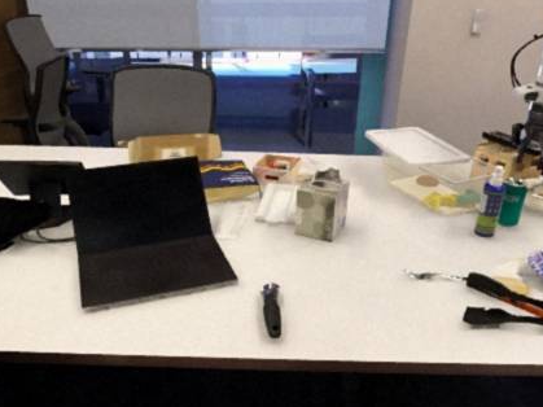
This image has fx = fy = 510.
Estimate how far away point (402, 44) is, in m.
2.781
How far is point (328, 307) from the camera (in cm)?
108.5
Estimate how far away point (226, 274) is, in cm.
118.2
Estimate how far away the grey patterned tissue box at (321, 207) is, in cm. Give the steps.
Actual size ~ 18.3 cm
Edges: (318, 239), (325, 171)
Size in pixels = sqrt((325 - 318)**2 + (239 - 171)**2) = 68 px
Depth = focal length * actual size / size in pixels = 510 * 18.3 / 68 = 137.2 cm
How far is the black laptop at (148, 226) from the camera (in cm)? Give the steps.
Actual size ~ 34.5 cm
Edges: (75, 240), (209, 216)
Size in pixels = sqrt((209 - 75)**2 + (240 - 216)**2) = 136 px
Depth = focal length * actual size / size in pixels = 510 * 34.5 / 136 = 129.4 cm
